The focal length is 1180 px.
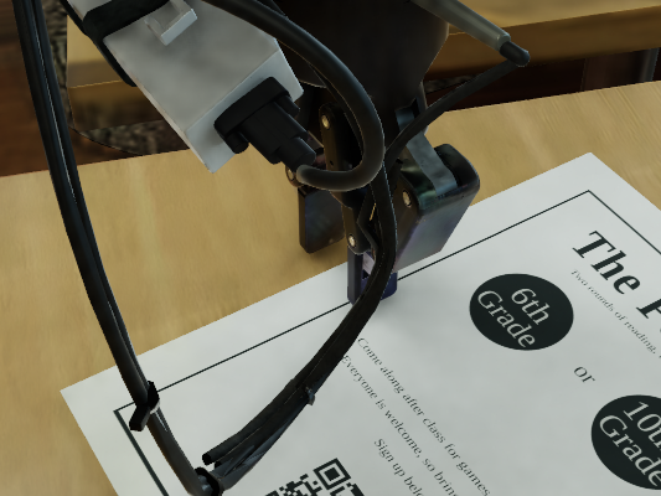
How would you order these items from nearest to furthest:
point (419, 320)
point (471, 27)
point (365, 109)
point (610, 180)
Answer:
point (365, 109), point (471, 27), point (419, 320), point (610, 180)

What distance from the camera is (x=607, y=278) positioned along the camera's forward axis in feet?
1.713

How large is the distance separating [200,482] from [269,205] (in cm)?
25.5

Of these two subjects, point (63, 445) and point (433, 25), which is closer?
point (433, 25)

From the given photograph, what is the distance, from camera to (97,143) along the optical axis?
1737mm

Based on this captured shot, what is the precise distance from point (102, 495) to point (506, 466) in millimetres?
154

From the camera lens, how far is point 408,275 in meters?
0.524

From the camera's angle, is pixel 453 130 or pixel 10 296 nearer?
pixel 10 296

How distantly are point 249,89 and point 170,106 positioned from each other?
0.023 metres

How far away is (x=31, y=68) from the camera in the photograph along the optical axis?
0.242 m

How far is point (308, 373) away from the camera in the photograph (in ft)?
1.268

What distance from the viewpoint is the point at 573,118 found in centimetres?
60.4

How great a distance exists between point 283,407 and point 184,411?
10.7cm

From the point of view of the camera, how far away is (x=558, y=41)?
657 millimetres

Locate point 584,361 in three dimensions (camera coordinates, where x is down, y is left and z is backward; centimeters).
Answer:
(4.7, -10.5, -48.8)

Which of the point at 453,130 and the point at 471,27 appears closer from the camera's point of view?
the point at 471,27

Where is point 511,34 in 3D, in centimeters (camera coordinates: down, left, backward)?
(-11.7, -9.9, -64.6)

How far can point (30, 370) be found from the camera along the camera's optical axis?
49.0 cm

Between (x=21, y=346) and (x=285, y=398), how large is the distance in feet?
0.545

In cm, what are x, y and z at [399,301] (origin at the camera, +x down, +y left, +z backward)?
(2.3, -3.0, -51.4)

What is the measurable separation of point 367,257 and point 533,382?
8.4cm

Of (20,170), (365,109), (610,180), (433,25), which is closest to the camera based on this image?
(365,109)

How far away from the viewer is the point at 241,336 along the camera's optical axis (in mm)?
500
